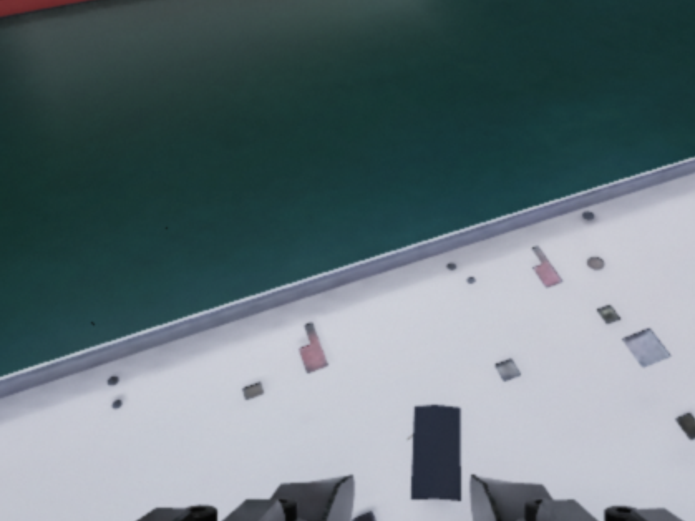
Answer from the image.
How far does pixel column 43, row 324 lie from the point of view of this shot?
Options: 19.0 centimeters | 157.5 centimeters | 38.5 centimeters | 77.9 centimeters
38.5 centimeters
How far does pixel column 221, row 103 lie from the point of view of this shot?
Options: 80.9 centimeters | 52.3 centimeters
52.3 centimeters
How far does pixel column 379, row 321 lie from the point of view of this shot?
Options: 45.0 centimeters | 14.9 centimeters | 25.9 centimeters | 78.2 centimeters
25.9 centimeters
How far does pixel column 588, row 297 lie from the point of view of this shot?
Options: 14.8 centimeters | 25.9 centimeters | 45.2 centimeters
25.9 centimeters
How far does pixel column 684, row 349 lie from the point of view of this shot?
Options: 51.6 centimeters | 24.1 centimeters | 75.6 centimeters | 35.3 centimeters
24.1 centimeters
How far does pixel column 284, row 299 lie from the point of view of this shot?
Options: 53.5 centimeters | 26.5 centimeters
26.5 centimeters
